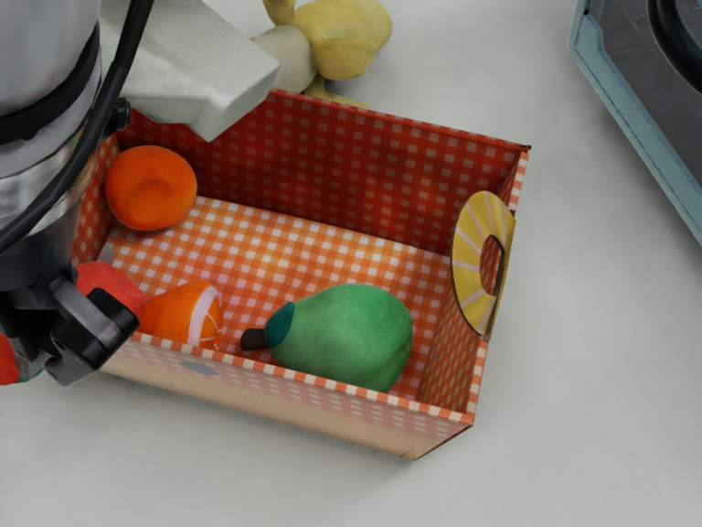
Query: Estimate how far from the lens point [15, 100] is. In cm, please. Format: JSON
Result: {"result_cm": 35.9}
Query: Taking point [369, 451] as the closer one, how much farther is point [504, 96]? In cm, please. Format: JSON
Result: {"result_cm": 14.7}
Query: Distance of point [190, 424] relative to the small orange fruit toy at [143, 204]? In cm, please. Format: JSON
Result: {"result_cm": 13.2}
